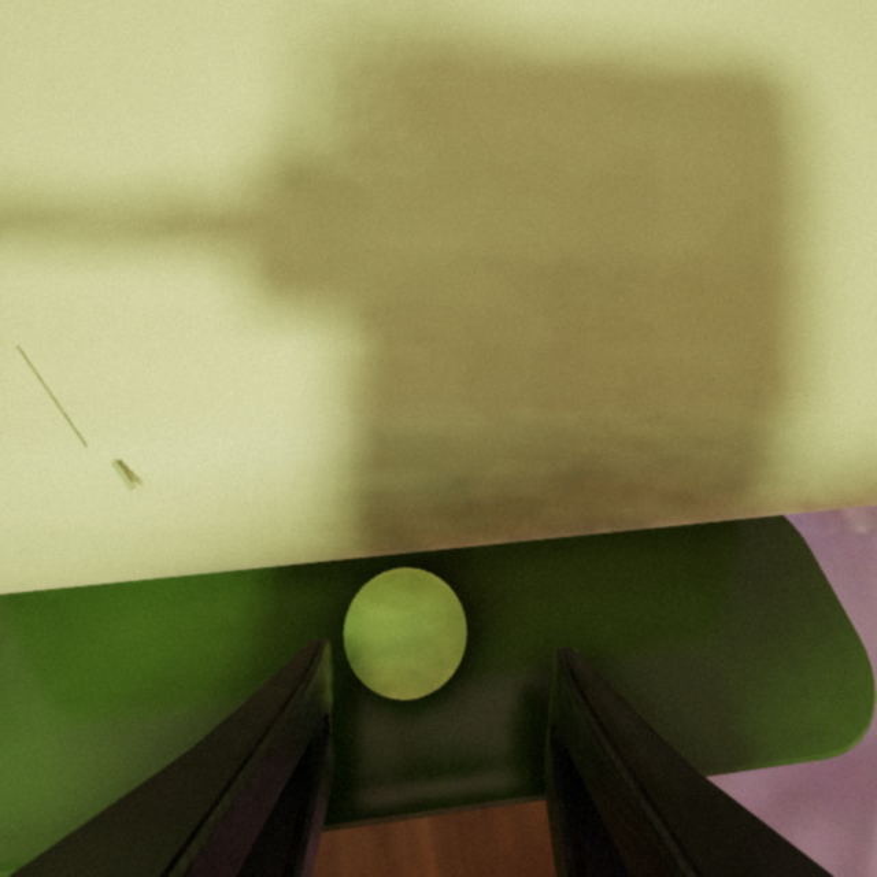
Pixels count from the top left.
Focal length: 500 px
[request] You're looking through the wrist camera. How would you move to aim straight at the surface at (562, 569)?
[reply] 1.2 in to the right; 0.0 in up
[request] sideways move needed to align with the surface at (851, 643)?
[reply] 3.6 in to the right
[request] What lateral offset separates the surface at (469, 639) from the gripper's fingertips?
[reply] 0.3 in to the right
[request] Find the depth of the surface at (562, 569).
[reply] 4.7 in
[request] How far forward until the jaws are level with the surface at (469, 639)?
[reply] 0.7 in
